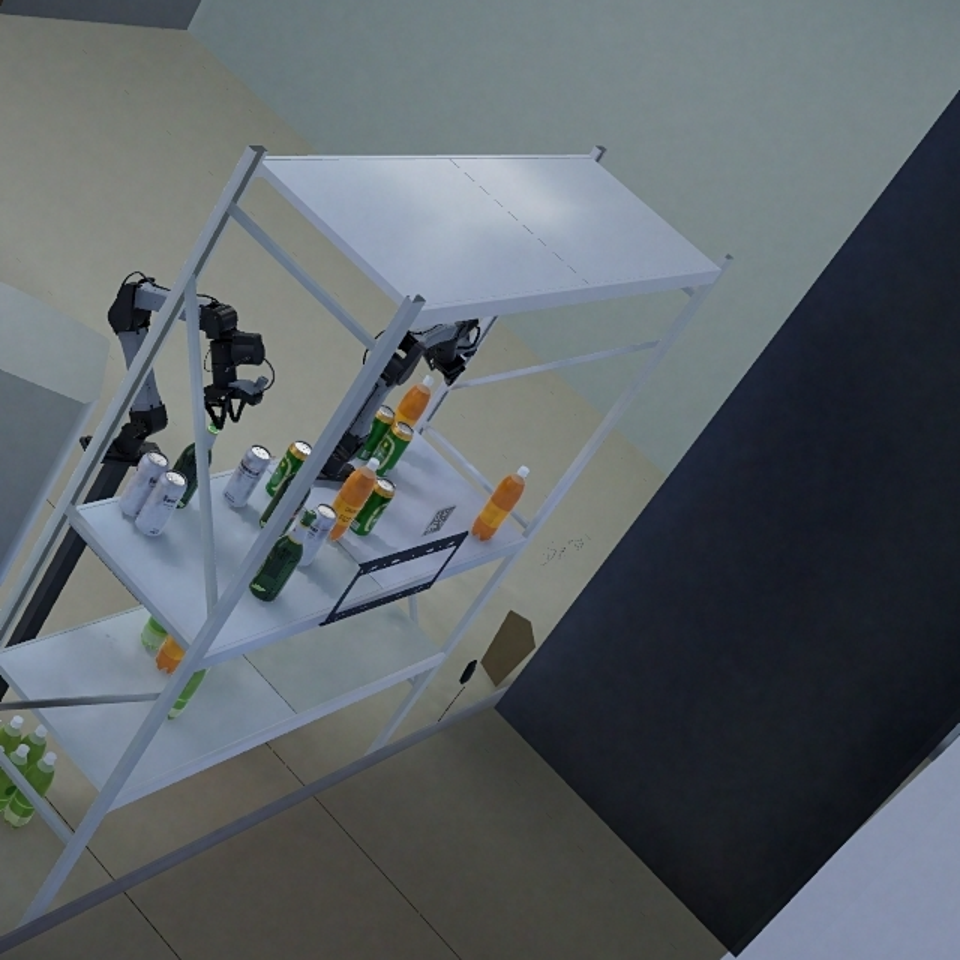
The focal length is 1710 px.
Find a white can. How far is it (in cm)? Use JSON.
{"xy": [158, 465], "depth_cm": 395.0}
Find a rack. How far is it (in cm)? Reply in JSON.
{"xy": [222, 213], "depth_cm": 347.7}
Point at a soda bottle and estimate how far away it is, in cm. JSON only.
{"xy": [489, 527], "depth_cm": 474.6}
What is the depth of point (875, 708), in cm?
519.2
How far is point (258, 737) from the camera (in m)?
4.43
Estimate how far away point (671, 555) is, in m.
5.49
